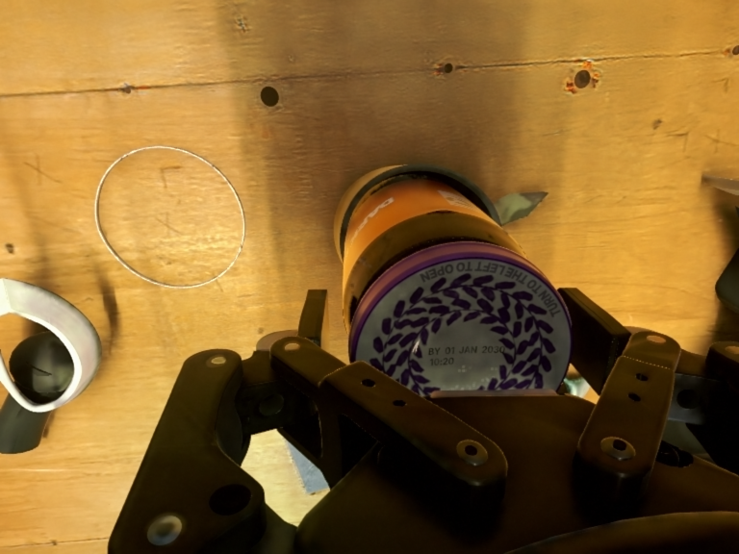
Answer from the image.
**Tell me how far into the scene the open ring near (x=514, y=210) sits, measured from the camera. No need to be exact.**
It's about 23 centimetres away.

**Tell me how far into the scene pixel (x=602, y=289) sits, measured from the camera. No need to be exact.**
It's about 27 centimetres away.

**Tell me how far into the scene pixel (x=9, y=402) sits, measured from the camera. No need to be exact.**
It's about 25 centimetres away.

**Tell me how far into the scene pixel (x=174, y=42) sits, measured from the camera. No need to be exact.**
It's about 21 centimetres away.

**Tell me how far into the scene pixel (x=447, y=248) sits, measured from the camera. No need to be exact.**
It's about 12 centimetres away.

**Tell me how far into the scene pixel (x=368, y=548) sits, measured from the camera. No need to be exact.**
It's about 7 centimetres away.

